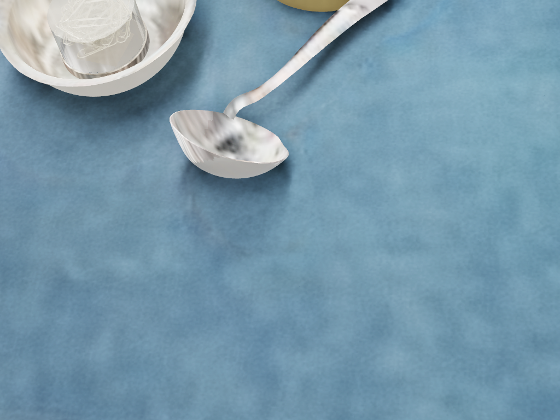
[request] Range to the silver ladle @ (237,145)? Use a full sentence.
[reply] In this image, the depth of the silver ladle @ (237,145) is roughly 79.1 cm.
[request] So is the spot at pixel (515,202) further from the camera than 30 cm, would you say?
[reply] yes
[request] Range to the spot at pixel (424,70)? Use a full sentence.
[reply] Measured from the camera, the spot at pixel (424,70) is 80.6 cm away.
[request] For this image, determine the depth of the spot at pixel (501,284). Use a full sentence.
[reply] Relative to the camera, the spot at pixel (501,284) sits at a depth of 71.1 cm.
